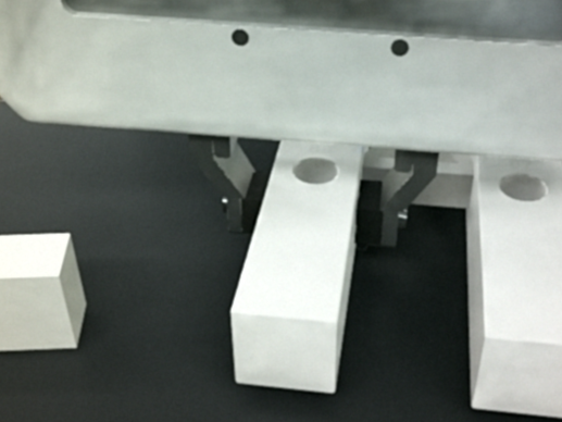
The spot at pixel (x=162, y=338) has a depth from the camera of 27.9 cm.
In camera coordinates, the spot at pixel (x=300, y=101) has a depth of 25.2 cm.
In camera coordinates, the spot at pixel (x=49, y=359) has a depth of 27.3 cm.
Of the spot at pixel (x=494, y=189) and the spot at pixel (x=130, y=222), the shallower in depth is the spot at pixel (x=494, y=189).
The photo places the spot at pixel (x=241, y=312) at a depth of 23.6 cm.
